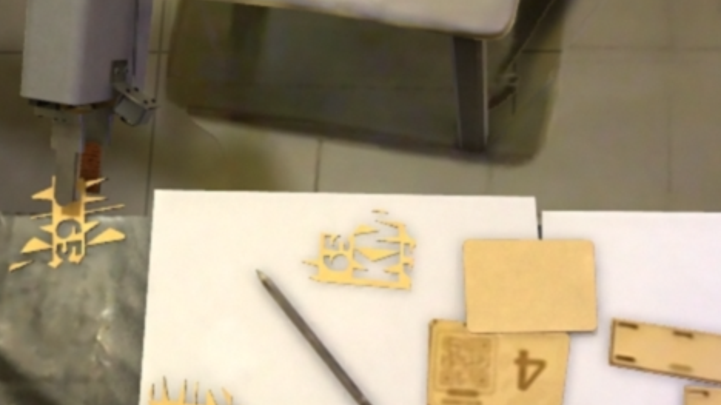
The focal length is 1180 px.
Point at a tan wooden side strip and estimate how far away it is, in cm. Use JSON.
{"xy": [669, 348], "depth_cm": 85.2}
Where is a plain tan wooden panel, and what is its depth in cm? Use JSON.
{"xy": [558, 291], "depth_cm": 86.8}
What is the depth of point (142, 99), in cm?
89.9
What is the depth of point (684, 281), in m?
0.866
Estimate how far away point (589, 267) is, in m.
0.871
